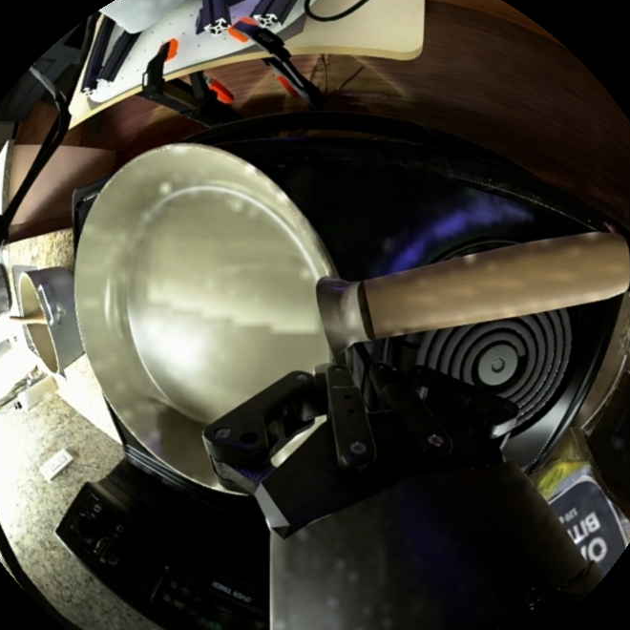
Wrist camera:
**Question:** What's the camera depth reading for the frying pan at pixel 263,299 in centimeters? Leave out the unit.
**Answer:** 19.1

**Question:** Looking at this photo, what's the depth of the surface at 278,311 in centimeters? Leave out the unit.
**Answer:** 19.0

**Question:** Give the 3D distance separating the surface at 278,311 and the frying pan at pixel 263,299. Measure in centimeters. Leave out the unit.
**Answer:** 1.4

